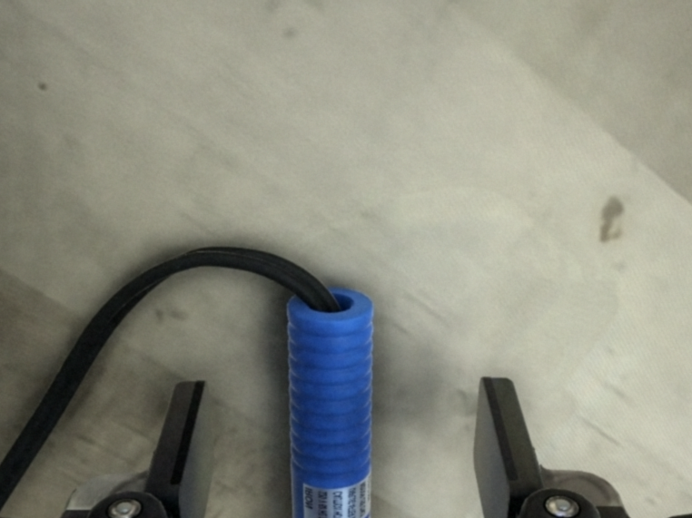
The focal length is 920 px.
How far does the hand have to reach forward to get level with point (507,181)? Use centimeters. A rough figure will do.
1 centimeter
Check whether the end effector's approach axis comes within 4 centimeters of point (507,181).
[1] Yes
[2] No
2
how to center the jaws on point (644,10)? left or right, up or down, how much
[1] 5 centimeters right / 8 centimeters up
[2] 5 centimeters right / 8 centimeters down
[3] 5 centimeters left / 8 centimeters up
[4] 5 centimeters left / 8 centimeters down
1
